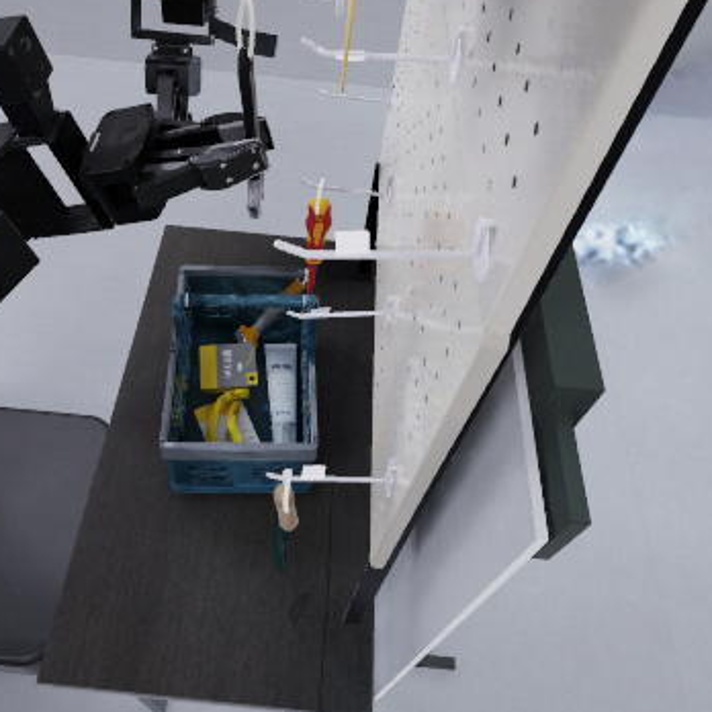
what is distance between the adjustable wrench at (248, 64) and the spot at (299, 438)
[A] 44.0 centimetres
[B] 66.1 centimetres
B
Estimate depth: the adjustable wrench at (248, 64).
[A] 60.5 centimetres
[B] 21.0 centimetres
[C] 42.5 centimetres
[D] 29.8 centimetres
C
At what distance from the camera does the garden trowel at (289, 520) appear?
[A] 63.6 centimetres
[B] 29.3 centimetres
A
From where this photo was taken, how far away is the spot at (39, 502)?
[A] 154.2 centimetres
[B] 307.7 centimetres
A
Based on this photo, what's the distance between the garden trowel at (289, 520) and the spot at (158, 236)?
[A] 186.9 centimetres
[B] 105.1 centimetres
A
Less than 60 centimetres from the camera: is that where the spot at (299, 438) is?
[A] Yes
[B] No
B
